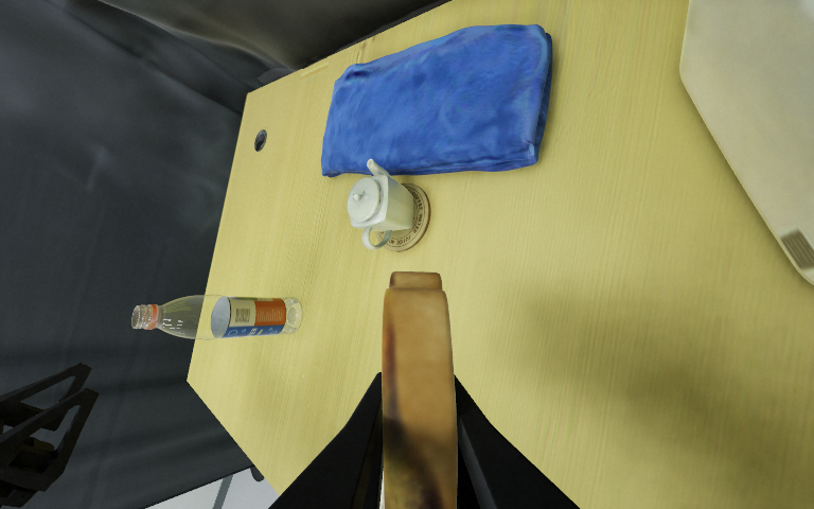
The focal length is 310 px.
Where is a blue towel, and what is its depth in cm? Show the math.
Pixel: (392, 108)
Endpoints: (433, 39), (440, 173)
Size in the image = √((440 - 433)² + (173 - 39)²) = 134 px
True size ≈ 16.7 cm
Distance from the camera = focal length × true size / size in the image = 310 × 16.7 / 134 = 38.6 cm
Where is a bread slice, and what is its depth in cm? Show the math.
Pixel: (434, 434)
Endpoints: (381, 391), (454, 389)
Size in the image = √((454 - 381)² + (391 - 389)²) = 73 px
True size ≈ 2.0 cm
Distance from the camera = focal length × true size / size in the image = 310 × 2.0 / 73 = 8.5 cm
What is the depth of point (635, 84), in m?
0.274
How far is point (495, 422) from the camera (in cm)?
30.7
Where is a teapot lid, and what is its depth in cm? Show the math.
Pixel: (358, 203)
Endpoints: (353, 219), (373, 179)
Size in the image = √((373 - 353)² + (219 - 179)²) = 45 px
True size ≈ 5.3 cm
Distance from the camera = focal length × true size / size in the image = 310 × 5.3 / 45 = 36.5 cm
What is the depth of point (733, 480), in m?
0.206
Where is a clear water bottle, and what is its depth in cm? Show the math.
Pixel: (246, 317)
Endpoints: (217, 294), (217, 338)
Size in the image = 338 - 294 = 44 px
True size ≈ 6.0 cm
Distance from the camera = focal length × true size / size in the image = 310 × 6.0 / 44 = 42.3 cm
